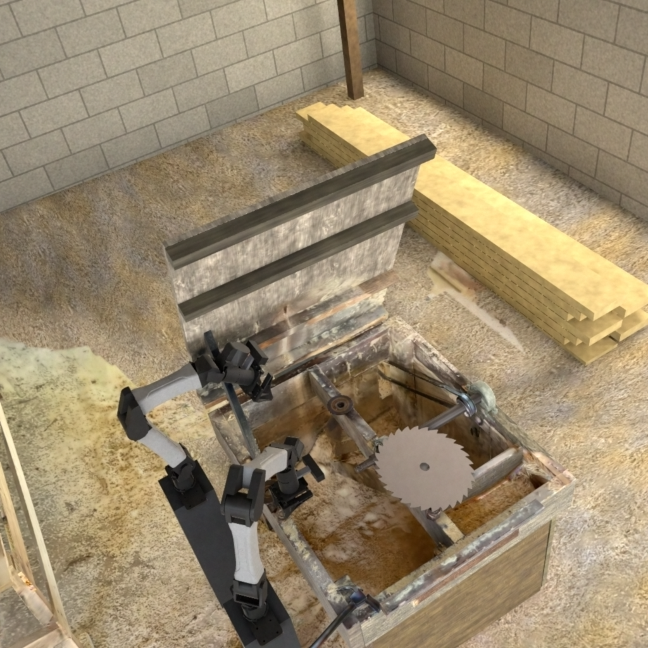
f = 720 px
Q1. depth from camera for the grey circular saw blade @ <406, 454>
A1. Roughly 2.20 metres.

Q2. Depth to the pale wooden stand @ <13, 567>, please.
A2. Roughly 2.15 metres.

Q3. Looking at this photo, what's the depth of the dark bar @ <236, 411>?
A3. Roughly 2.24 metres.

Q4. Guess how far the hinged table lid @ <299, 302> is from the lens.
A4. Roughly 2.33 metres.

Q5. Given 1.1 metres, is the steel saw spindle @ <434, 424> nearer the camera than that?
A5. No.

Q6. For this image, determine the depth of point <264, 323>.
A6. Roughly 2.31 metres.

